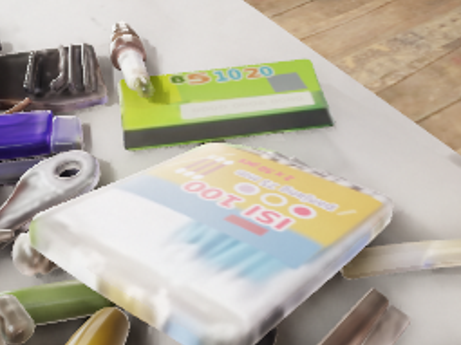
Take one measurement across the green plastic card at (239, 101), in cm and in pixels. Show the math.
Real size ~ 9.1 cm
Edges: (121, 116), (323, 91)
Apparent size = sqrt((323 - 121)**2 + (116 - 91)**2) = 204 px
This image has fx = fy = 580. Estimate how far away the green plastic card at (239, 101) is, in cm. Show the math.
Distance = focal length * real size / apparent size = 580 * 9.1 / 204 = 25.9 cm
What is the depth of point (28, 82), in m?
0.248
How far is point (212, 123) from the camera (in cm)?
24.8
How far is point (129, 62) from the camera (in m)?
0.262
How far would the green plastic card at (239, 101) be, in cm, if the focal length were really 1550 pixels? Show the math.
Distance = focal length * real size / apparent size = 1550 * 9.1 / 204 = 69.1 cm
